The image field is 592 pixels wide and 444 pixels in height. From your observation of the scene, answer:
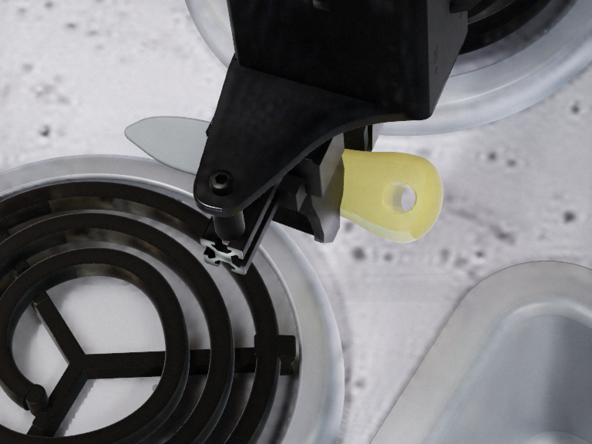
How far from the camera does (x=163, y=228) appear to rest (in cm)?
53.9

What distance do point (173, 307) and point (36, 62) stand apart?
104 millimetres

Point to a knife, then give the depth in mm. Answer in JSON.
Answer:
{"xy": [388, 179], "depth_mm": 481}

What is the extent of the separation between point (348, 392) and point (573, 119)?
0.106m

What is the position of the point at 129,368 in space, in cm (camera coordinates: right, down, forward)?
(-4.3, 3.8, 51.1)

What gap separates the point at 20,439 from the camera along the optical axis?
0.495m

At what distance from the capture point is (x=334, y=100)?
434 mm

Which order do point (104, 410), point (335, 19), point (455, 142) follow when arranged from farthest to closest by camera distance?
point (455, 142) → point (104, 410) → point (335, 19)

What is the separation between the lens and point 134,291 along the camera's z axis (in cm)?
52.9

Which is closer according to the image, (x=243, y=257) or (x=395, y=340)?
(x=243, y=257)

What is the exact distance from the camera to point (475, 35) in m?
0.553

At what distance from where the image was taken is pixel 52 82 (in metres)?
0.573

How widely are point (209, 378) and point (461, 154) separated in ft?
0.341

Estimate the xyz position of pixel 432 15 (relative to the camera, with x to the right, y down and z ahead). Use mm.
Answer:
(28, -43, 407)

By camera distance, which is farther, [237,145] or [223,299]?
[223,299]

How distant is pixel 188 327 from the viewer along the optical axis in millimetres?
523

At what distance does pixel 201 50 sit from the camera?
0.576 metres

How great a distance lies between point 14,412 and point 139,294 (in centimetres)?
4.6
